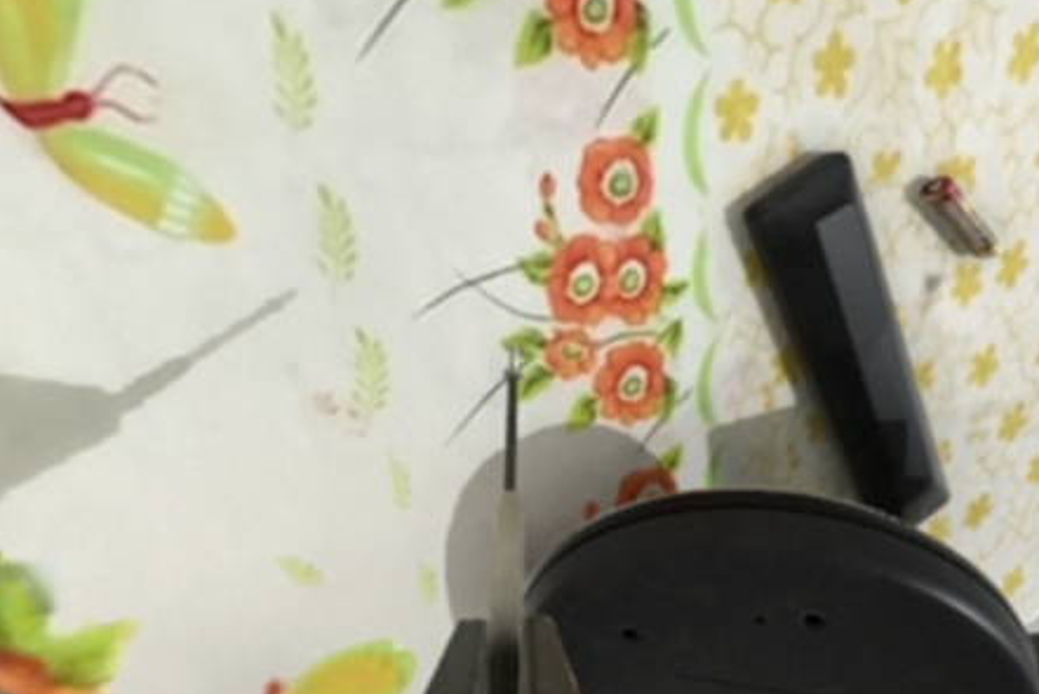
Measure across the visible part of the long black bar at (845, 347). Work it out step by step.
Real span ≈ 3.9 cm
Opposite edges: (799, 363), (902, 329)
Span in the image = √((902 − 799)² + (363 − 329)²) = 108 px
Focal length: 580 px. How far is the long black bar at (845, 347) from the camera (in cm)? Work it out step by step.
Distance from the camera = focal length × real span ÷ span in the image = 580 × 3.9 ÷ 108 = 20.9 cm
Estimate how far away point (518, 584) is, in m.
0.099
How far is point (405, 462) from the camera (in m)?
0.197
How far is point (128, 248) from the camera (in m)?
0.157
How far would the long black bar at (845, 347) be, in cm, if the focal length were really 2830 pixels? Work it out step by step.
Distance from the camera = focal length × real span ÷ span in the image = 2830 × 3.9 ÷ 108 = 102.2 cm
